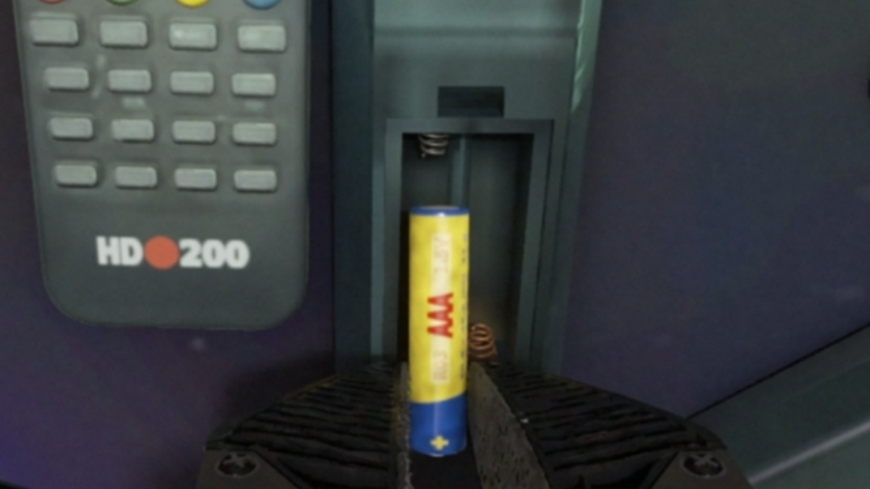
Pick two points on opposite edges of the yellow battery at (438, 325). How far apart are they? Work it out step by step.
Physical span ~ 4.4 cm
Edges: (438, 205), (438, 456)
Span in pixels = 456 - 205 = 251 px
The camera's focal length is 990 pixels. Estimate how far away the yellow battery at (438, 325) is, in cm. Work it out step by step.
Depth = focal length * physical span / span in pixels = 990 * 4.4 / 251 = 17.4 cm
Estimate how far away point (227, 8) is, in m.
0.158
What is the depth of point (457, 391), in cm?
17.2
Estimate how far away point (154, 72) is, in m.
0.163
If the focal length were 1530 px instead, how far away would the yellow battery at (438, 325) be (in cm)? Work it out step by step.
Depth = focal length * physical span / span in pixels = 1530 * 4.4 / 251 = 26.8 cm
